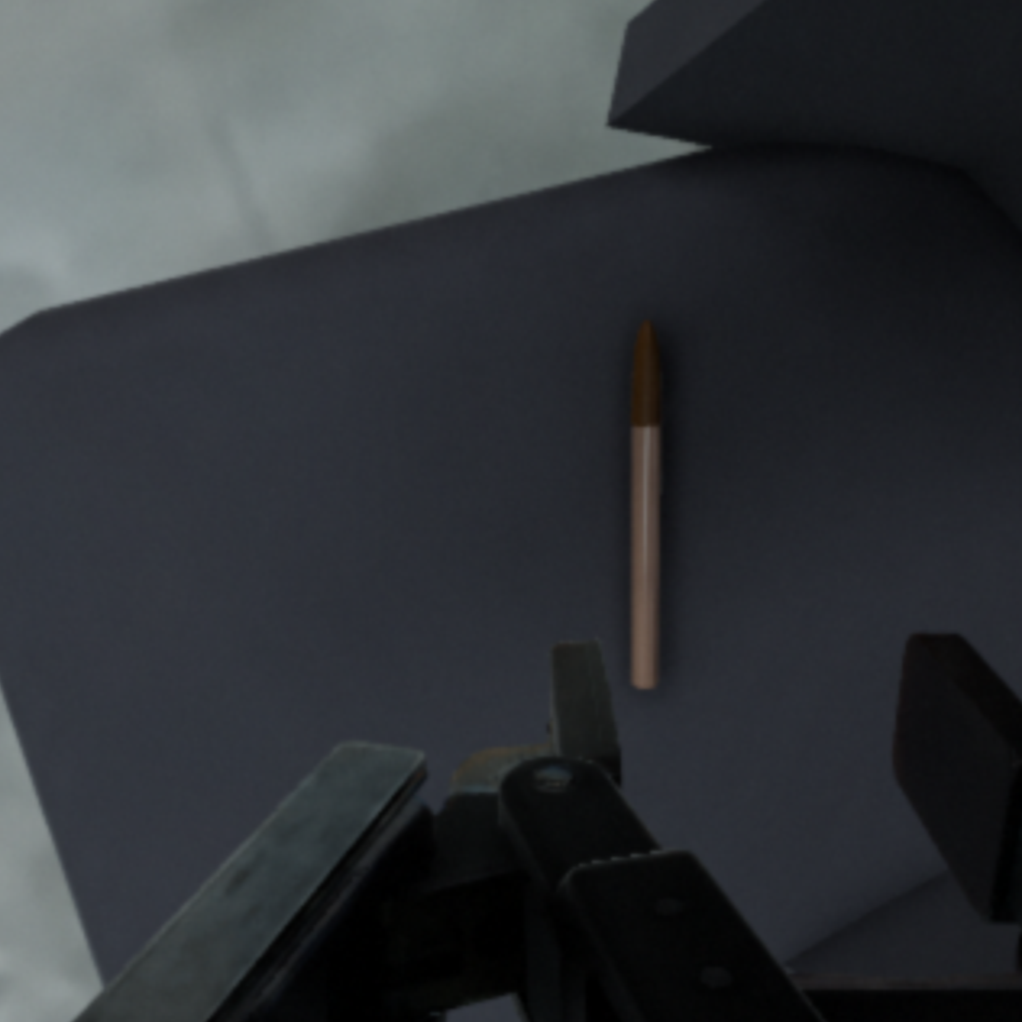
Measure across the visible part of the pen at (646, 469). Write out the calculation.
Actual size ≈ 12.7 cm
Endpoints: (646, 320), (646, 688)
Size in the image = 688 - 320 = 368 px
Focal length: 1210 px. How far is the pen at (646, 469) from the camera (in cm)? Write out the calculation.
Depth = focal length × actual size / size in the image = 1210 × 12.7 / 368 = 41.8 cm
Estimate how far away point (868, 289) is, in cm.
39.7
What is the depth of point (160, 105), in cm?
84.8
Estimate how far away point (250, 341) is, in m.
0.419
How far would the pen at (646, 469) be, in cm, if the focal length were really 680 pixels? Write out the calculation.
Depth = focal length × actual size / size in the image = 680 × 12.7 / 368 = 23.5 cm
